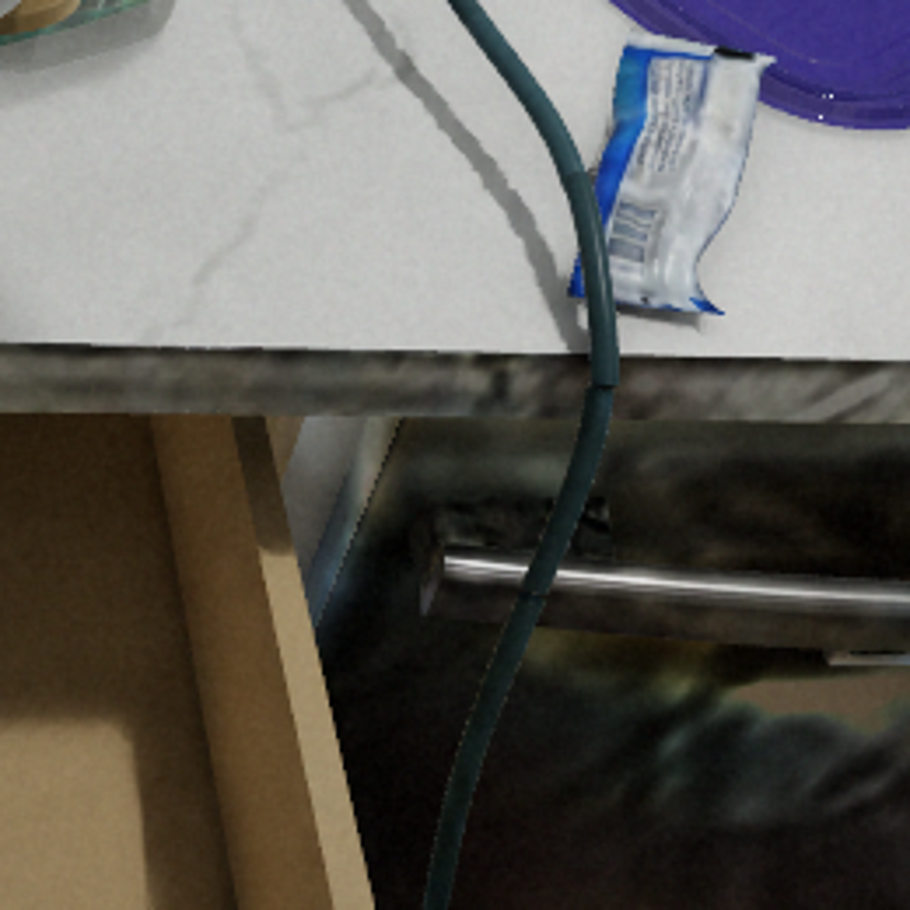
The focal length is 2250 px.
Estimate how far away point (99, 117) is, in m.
0.708
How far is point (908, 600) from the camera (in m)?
0.756
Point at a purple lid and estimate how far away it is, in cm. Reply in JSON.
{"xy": [897, 47], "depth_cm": 81.5}
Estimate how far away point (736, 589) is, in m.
0.745
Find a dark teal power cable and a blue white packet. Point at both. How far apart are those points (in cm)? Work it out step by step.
Dark teal power cable: at (460, 778), depth ~ 72.3 cm
Blue white packet: at (663, 82), depth ~ 76.0 cm
Difference across the image ~ 23.9 cm
Depth difference = 76.0 - 72.3 = 3.7 cm
Distance = sqrt(difference across the image**2 + depth difference**2) = sqrt(23.9**2 + 3.7**2) = 24.2 cm
